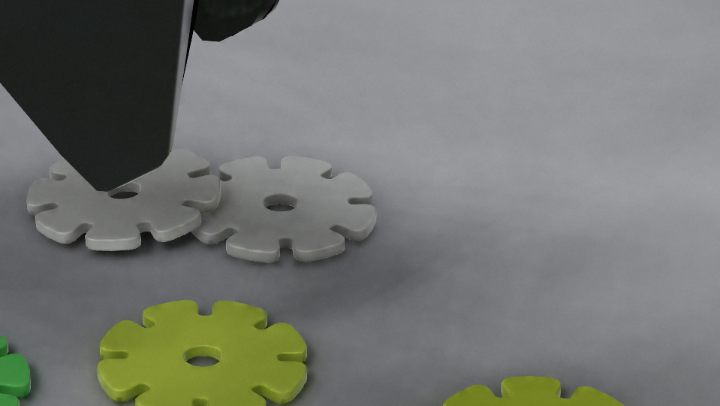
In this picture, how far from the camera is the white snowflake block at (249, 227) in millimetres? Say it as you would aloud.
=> Four hundred forty-eight millimetres
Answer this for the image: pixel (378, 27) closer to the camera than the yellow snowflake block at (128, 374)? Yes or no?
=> No
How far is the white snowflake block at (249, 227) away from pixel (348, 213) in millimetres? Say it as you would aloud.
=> Seventeen millimetres
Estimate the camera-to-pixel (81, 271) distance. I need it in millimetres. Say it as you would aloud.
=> Four hundred forty millimetres
